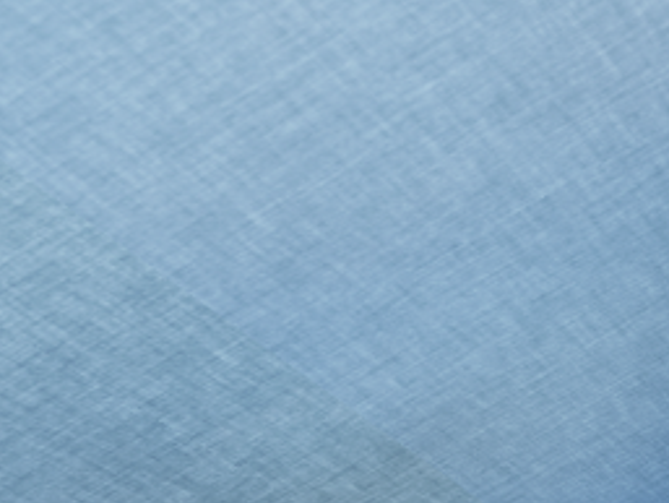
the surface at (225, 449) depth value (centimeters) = 57.1
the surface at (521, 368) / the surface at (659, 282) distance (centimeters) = 5.1
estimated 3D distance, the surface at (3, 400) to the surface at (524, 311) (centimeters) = 15.1
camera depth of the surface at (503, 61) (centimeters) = 46.5
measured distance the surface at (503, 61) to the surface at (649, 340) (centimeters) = 15.7
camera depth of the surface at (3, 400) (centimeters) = 51.8
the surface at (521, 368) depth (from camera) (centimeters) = 58.3
